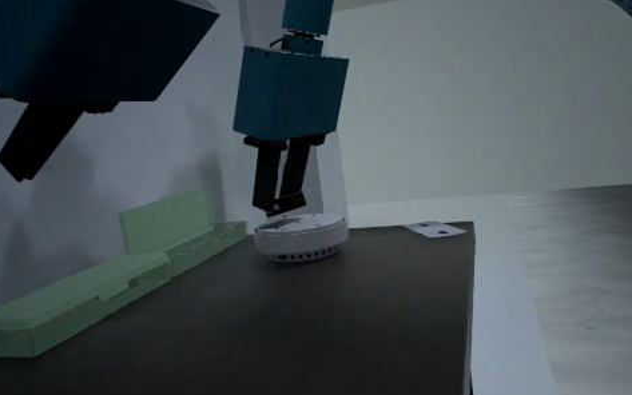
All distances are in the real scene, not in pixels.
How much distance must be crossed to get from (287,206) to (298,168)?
51 millimetres

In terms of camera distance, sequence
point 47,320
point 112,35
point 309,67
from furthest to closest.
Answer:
point 309,67, point 47,320, point 112,35

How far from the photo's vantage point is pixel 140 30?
0.321 meters

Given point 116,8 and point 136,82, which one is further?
point 136,82

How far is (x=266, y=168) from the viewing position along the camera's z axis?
1.876 ft

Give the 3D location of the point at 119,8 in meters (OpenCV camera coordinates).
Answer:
(-0.105, -0.101, 0.290)

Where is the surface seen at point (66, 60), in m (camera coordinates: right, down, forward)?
(-0.133, -0.073, 0.288)

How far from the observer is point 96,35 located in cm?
29.2

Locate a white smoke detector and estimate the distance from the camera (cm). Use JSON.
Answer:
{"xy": [293, 243], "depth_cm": 55.5}

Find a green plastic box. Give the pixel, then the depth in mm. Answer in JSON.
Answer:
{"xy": [194, 224], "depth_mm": 711}

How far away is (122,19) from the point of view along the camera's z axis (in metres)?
0.299

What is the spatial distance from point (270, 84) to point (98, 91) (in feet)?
0.647

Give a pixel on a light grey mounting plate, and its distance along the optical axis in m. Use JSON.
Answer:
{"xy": [436, 228], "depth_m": 0.638}

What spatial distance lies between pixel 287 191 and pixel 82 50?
0.357 metres

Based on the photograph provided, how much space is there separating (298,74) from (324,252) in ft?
0.600

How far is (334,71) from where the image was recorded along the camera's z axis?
58.9cm

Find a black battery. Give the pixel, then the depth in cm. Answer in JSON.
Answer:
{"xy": [289, 199], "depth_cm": 59.3}

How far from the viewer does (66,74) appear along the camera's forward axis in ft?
0.976

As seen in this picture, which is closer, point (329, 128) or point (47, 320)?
point (47, 320)

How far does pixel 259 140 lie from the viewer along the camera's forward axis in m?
0.525

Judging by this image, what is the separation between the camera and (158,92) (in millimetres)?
402
